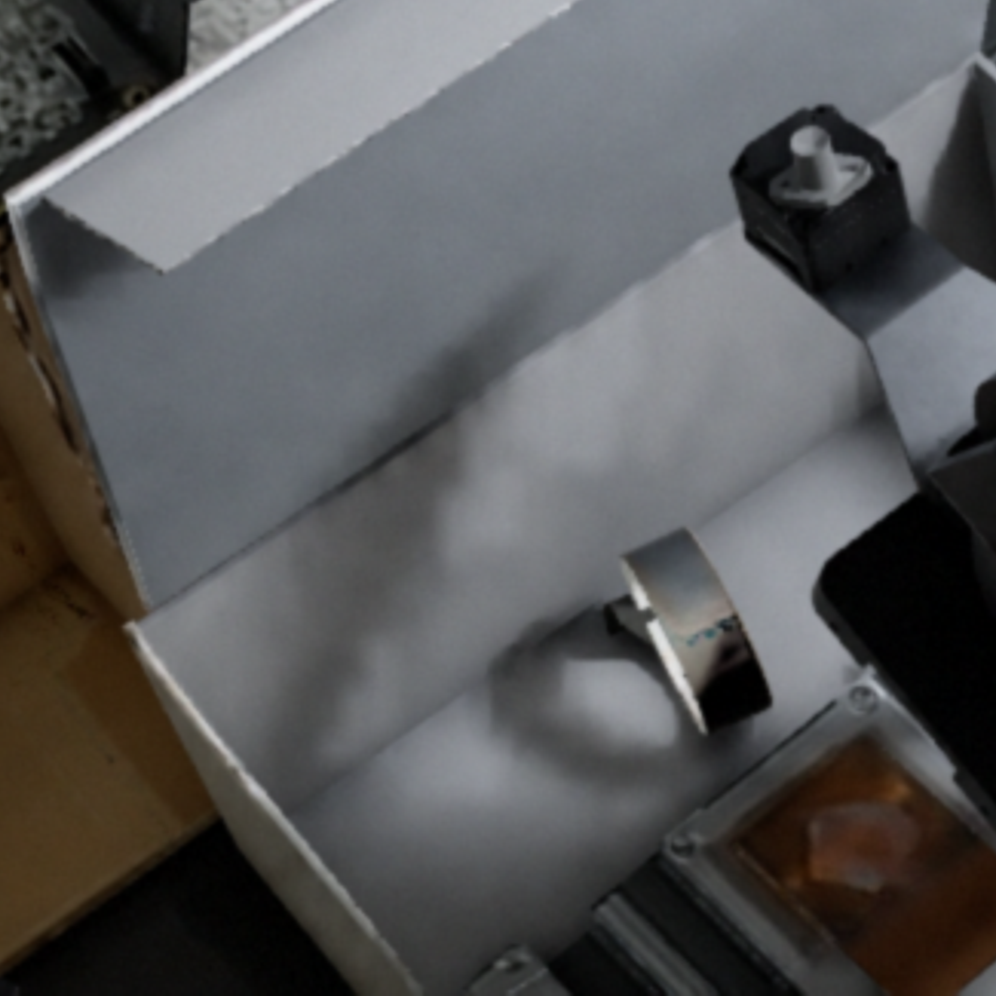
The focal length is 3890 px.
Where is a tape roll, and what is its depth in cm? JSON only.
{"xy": [684, 620], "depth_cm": 86.9}
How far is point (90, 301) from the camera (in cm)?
70.3
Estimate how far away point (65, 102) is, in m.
0.733
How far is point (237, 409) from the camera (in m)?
0.782
